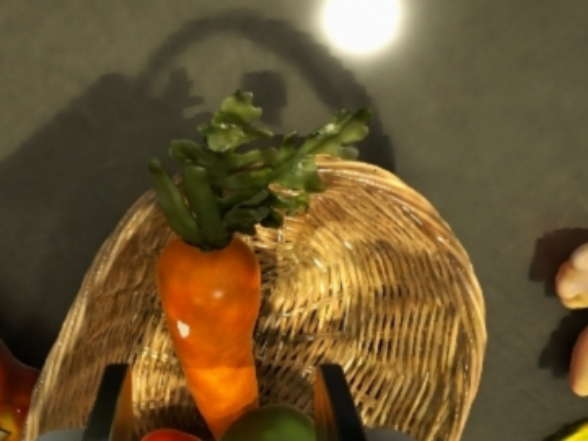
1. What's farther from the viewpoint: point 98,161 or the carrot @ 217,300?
point 98,161
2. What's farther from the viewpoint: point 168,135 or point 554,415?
point 554,415
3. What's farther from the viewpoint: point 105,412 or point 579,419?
point 579,419
